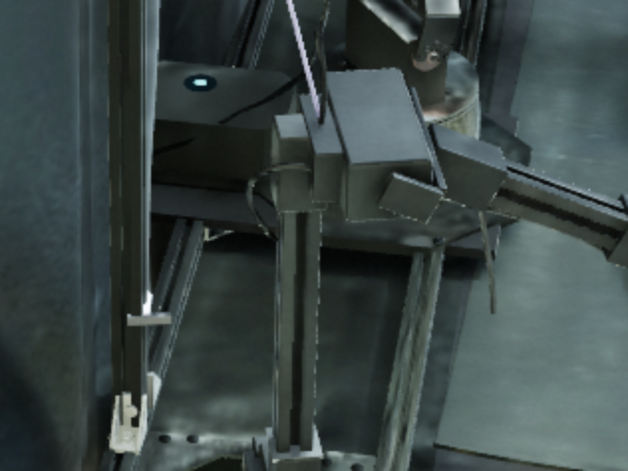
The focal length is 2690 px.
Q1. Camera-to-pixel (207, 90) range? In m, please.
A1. 1.99

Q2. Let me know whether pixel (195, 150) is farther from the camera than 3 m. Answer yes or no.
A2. No.

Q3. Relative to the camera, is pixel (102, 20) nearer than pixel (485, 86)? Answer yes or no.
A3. Yes.

